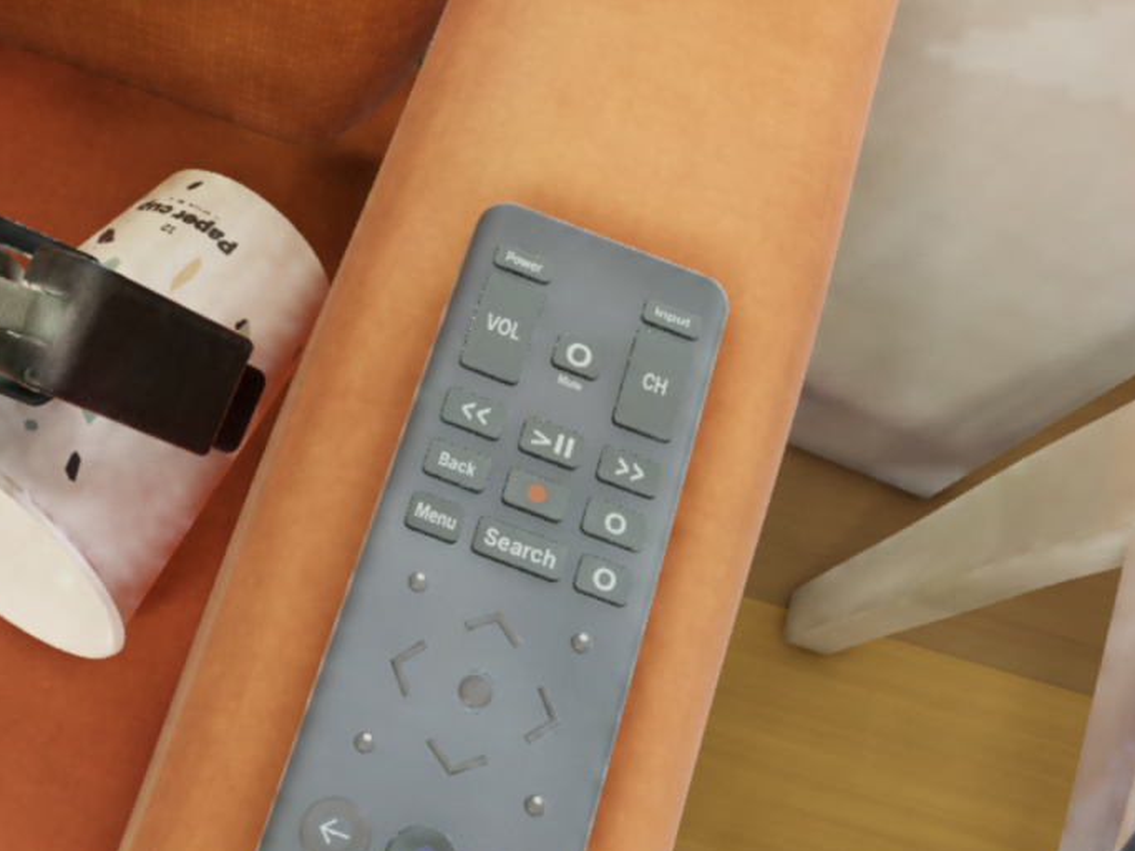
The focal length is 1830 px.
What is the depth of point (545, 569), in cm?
27.9
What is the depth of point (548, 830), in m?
0.265
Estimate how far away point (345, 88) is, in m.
0.490
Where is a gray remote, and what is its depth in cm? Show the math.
Location: (556, 347)
Opposite edges: (357, 559), (637, 656)
Size in pixels = √((637 − 357)² + (656 − 559)²) = 296 px
True size ≈ 4.5 cm
Distance = focal length × true size / size in pixels = 1830 × 4.5 / 296 = 27.8 cm
